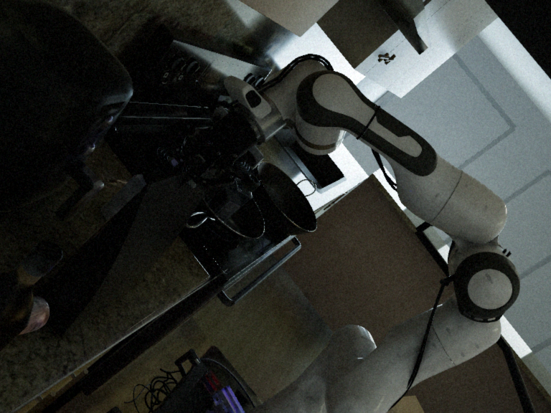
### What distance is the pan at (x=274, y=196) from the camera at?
76.5 inches

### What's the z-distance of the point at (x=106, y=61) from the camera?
36.2 inches

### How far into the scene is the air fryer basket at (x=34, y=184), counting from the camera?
35.1 inches

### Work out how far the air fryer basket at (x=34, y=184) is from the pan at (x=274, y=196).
44.7 inches

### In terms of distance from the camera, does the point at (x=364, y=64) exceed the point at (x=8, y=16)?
yes

